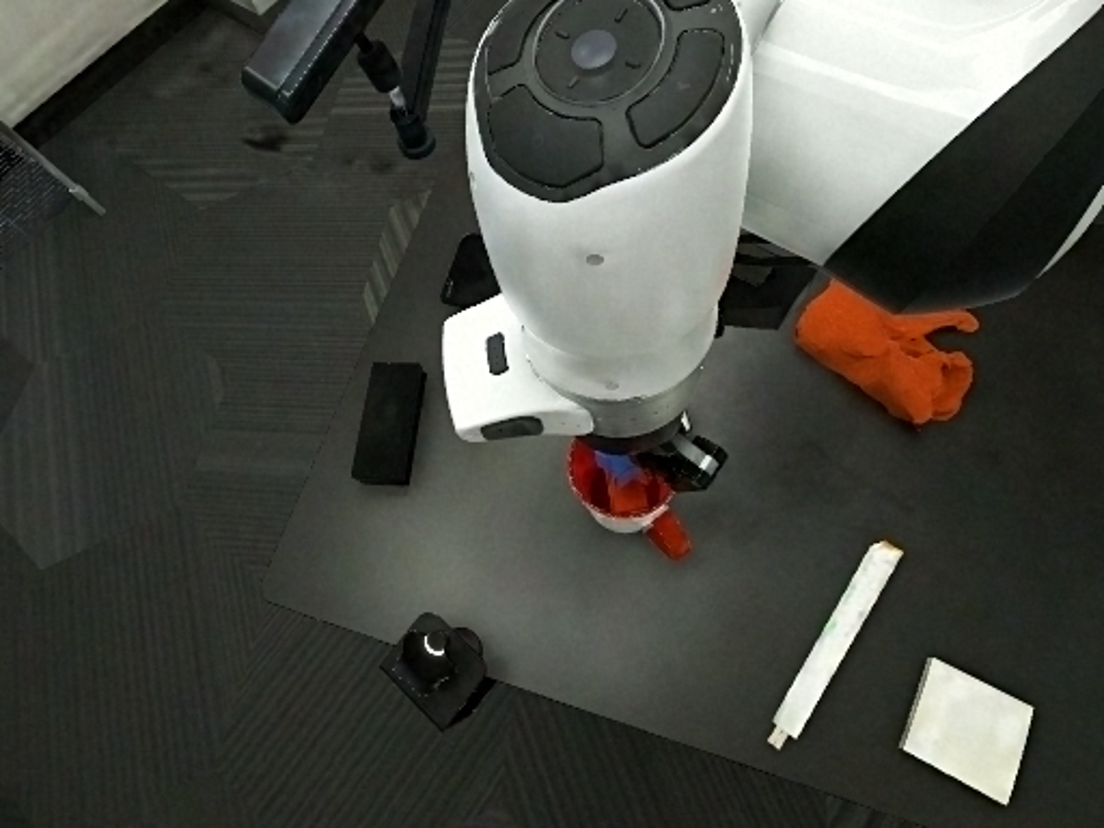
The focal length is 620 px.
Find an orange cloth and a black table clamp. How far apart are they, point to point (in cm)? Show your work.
Orange cloth: at (923, 371), depth ≈ 57.6 cm
Black table clamp: at (434, 673), depth ≈ 47.3 cm
Offset in the image plane ≈ 49.9 cm
Depth offset = 57.6 - 47.3 = 10.3 cm
Total distance = sqrt(offset in the image plane^2 + depth offset^2) = sqrt(49.9^2 + 10.3^2) = 51.0 cm
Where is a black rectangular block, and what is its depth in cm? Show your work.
Pixel: (404, 387)
Opposite edges: (379, 484), (399, 362)
Size in pixels = sqrt((399 - 379)^2 + (484 - 362)^2) = 124 px
Real size ≈ 13.0 cm
Distance from the camera = focal length * real size / size in pixels = 620 * 13.0 / 124 = 65.0 cm
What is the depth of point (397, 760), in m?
1.293
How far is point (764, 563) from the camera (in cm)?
56.0
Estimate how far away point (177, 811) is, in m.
1.308
